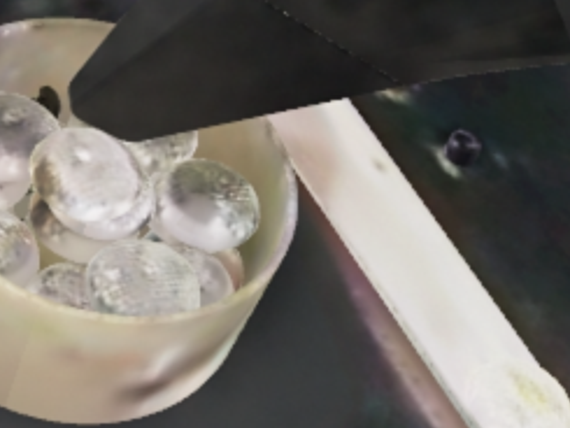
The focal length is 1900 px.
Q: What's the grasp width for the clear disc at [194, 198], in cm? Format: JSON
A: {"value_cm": 1.5}
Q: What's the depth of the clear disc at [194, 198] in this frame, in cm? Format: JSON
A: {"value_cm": 26.2}
